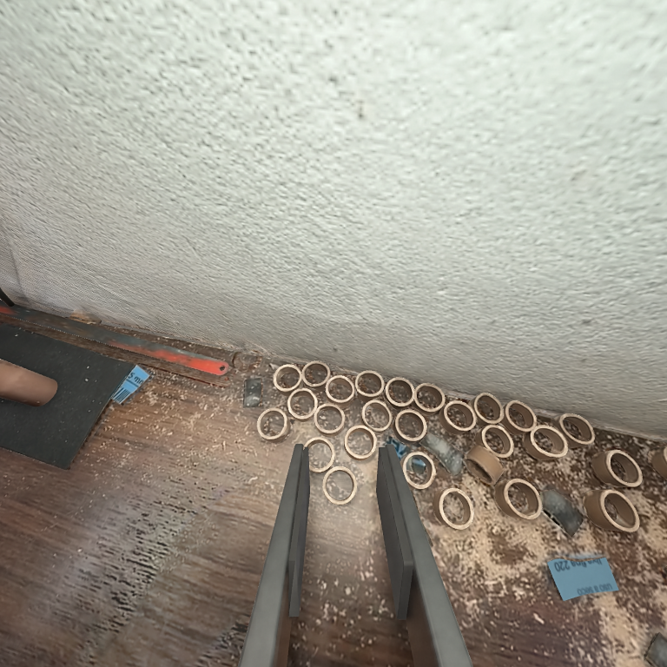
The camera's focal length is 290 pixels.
[INFO] the hacksaw blade located at column 147, row 349 depth beyond pixel column 336, row 618: 7.5 cm
[INFO] the beige ring located at column 328, row 473 distance from lens: 17.5 cm
[INFO] camera range to the blue scrap located at column 598, row 570: 15.8 cm
[INFO] depth at pixel column 362, row 464: 18.7 cm
[INFO] range to pixel column 424, row 577: 8.4 cm
[INFO] farther from viewpoint pixel column 293, row 610 vs pixel column 39, row 409: pixel column 39, row 409
